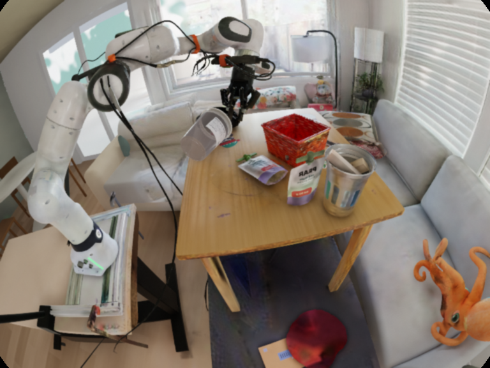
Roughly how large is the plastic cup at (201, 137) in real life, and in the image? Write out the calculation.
True span: about 16.9 cm
Edges: (185, 154), (225, 114)
Apparent span = sqrt((225 - 185)^2 + (154 - 114)^2) = 57 px
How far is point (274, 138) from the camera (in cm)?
52.0
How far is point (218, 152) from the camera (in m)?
0.614
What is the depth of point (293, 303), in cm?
72.7
